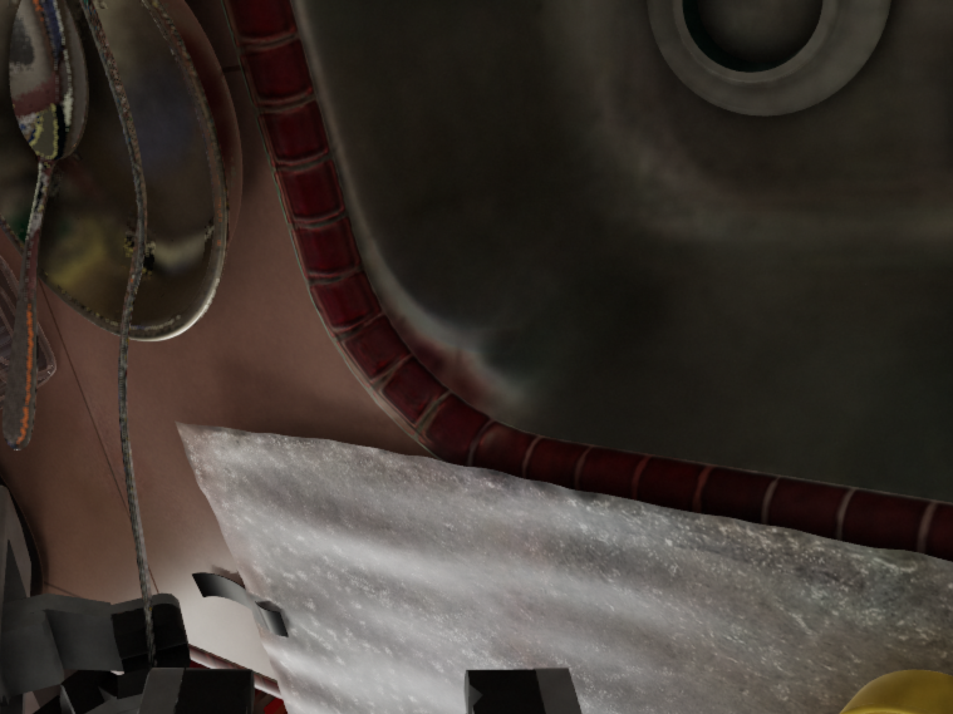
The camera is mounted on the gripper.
Q: Lateral offset direction of the point at x=689, y=261 relative to the TCP: left or right?
Options: right | left
A: right
Q: tcp to the point at x=689, y=261 along the approach axis, how far
Options: 0.788 m | 0.176 m | 0.478 m | 0.290 m
A: 0.290 m
